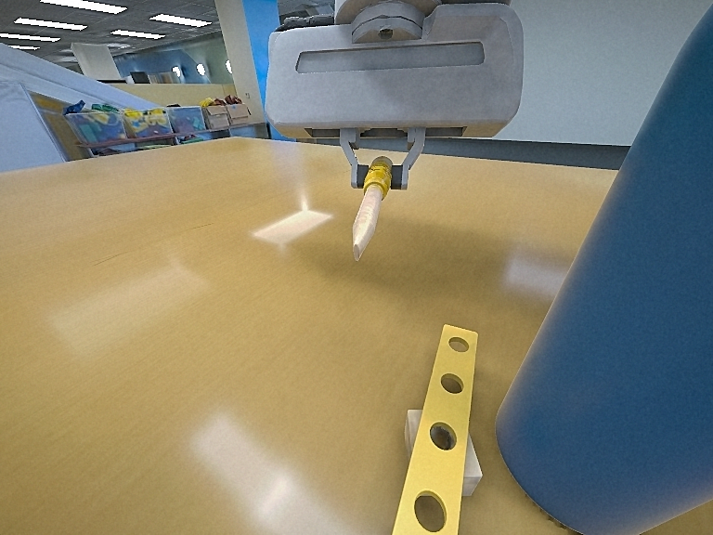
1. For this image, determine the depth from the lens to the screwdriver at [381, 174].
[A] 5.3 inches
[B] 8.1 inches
B
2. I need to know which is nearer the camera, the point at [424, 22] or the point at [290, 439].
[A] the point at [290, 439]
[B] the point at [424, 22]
A
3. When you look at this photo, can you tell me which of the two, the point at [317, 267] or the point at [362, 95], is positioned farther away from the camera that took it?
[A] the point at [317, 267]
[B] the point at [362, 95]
A
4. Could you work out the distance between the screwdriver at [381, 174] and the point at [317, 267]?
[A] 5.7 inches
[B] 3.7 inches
A
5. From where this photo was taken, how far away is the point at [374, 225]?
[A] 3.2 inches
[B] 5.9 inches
B
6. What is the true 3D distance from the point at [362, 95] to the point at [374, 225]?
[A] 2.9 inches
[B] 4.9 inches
B
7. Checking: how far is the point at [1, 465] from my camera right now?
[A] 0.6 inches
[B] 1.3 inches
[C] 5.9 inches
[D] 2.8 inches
C
